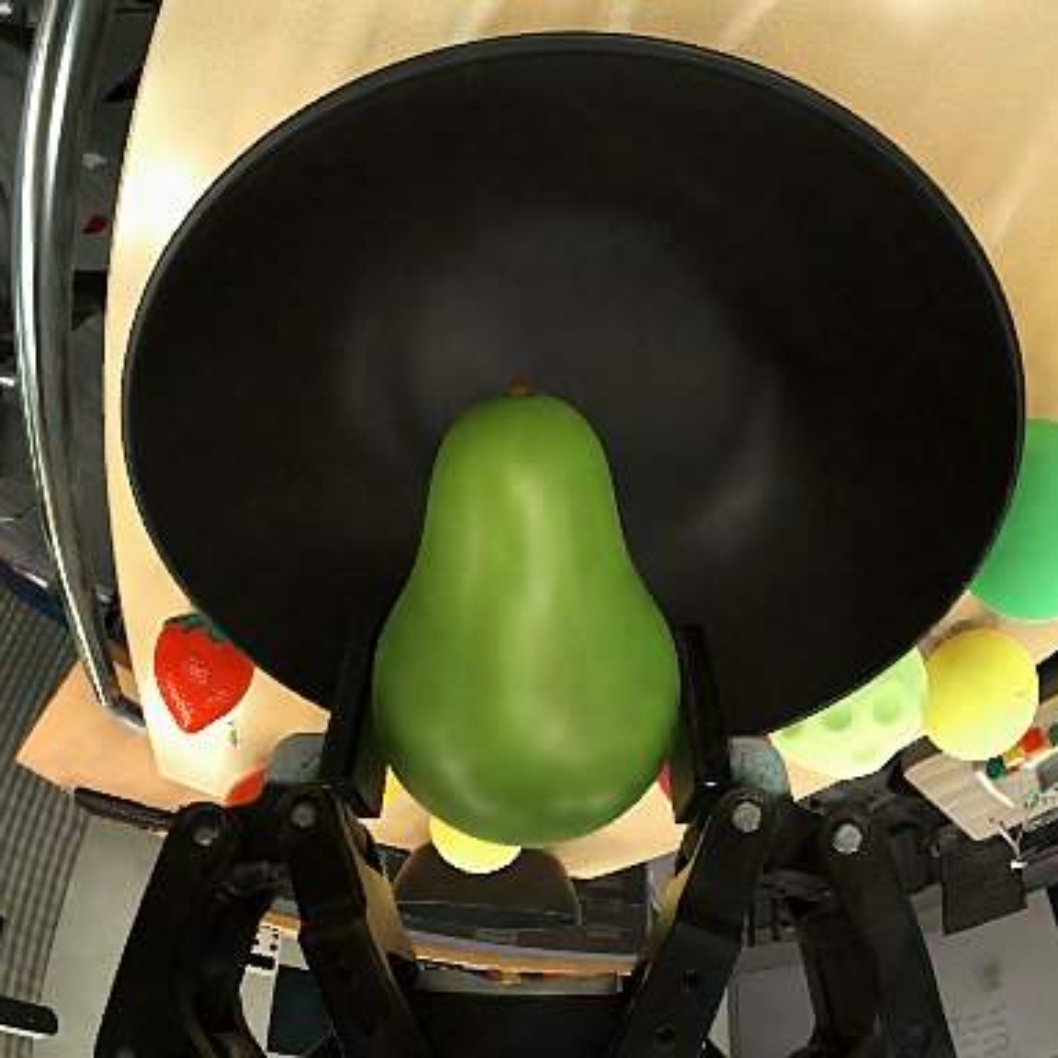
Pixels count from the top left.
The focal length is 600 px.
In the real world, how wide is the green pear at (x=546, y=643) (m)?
roughly 0.052 meters

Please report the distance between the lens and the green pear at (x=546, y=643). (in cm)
roughly 9.4 centimeters

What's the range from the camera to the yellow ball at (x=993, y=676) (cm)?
roughly 19.2 centimeters

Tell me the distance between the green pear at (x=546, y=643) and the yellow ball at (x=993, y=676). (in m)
roughly 0.213 meters

